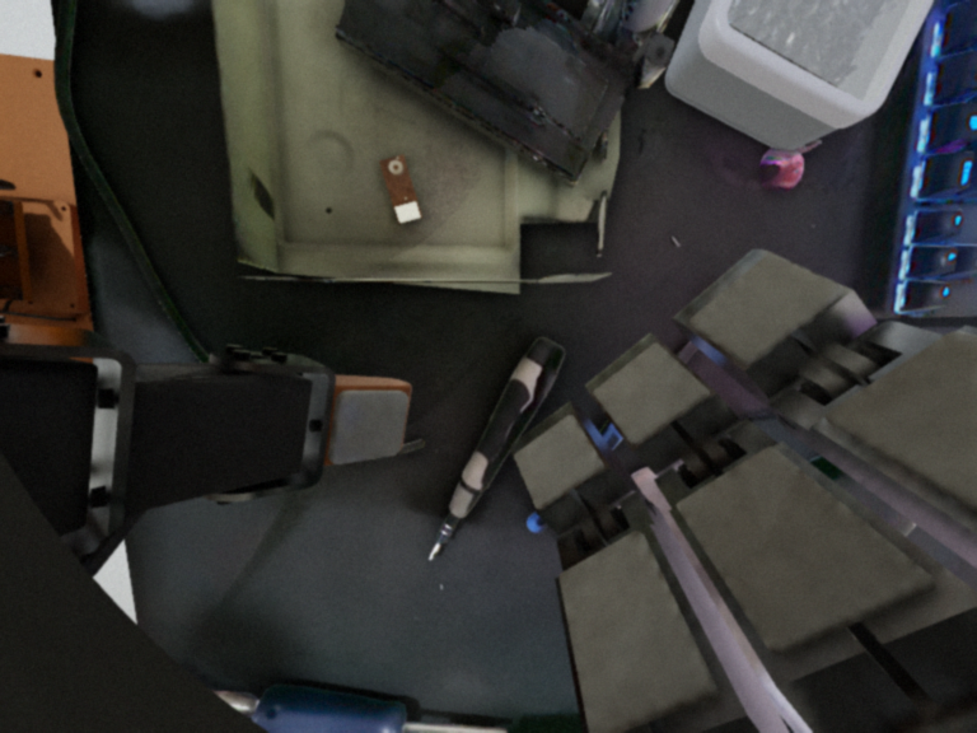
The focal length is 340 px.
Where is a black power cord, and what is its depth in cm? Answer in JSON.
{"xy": [126, 229], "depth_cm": 17.2}
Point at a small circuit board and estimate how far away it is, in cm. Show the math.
Location: (407, 209)
Endpoints: (391, 158), (410, 221)
Size in the image = √((410 − 391)² + (221 − 158)²) = 66 px
Physical size ≈ 3.2 cm
Depth = focal length × physical size / size in the image = 340 × 3.2 / 66 = 16.5 cm
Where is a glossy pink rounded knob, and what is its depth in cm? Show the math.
Location: (779, 173)
Endpoints: (759, 168), (802, 173)
Size in the image = √((802 − 759)² + (173 − 168)²) = 43 px
Physical size ≈ 2.4 cm
Depth = focal length × physical size / size in the image = 340 × 2.4 / 43 = 19.0 cm
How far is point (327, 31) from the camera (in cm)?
16.7
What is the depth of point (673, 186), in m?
0.196
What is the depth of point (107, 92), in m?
0.168
